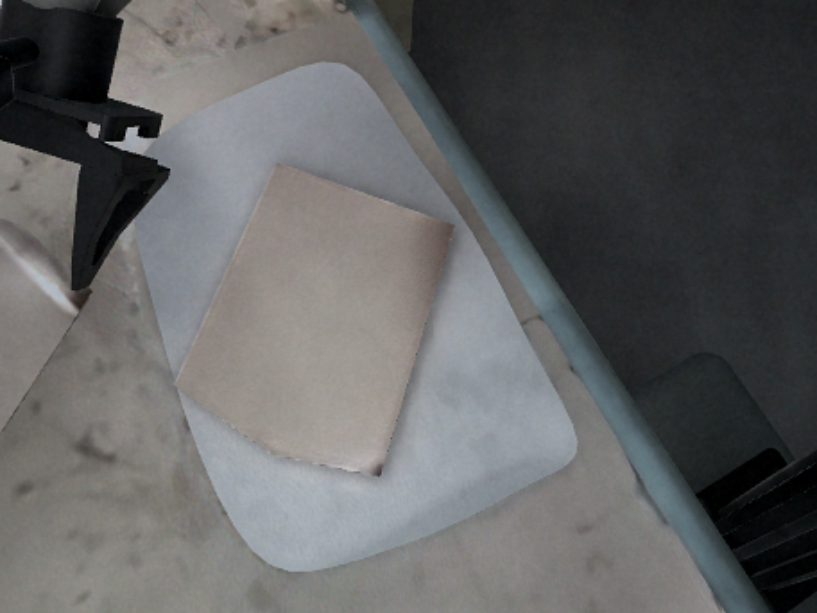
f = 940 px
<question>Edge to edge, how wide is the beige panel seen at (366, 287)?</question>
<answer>Just about 0.13 metres.</answer>
